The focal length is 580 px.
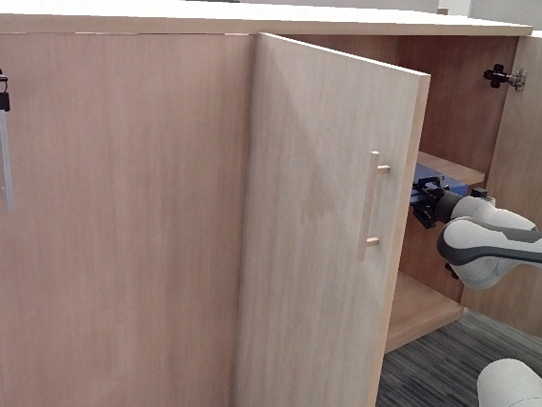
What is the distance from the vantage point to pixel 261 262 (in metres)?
1.058

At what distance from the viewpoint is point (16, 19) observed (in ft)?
2.460

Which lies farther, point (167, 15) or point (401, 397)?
point (401, 397)

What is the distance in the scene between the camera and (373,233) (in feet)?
2.431

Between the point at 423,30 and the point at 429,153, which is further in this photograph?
the point at 429,153

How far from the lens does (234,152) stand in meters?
1.039

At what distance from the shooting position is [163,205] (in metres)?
0.985

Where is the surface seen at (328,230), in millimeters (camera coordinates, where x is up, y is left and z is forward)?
(-39, -83, 840)

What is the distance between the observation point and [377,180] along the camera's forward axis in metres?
0.723

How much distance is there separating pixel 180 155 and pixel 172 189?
0.193 feet

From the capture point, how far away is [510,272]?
5.467 ft

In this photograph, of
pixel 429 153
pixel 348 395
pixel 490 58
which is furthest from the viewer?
pixel 429 153

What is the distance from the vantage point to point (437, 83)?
173.7cm

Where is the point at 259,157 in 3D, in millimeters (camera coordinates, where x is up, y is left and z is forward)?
(80, 20, 1021)

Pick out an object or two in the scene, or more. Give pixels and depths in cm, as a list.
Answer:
- cabinet door (368, 128): 72.9 cm

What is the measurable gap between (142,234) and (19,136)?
0.261 meters

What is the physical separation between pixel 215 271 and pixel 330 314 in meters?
0.314

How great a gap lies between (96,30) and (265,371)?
0.665 m
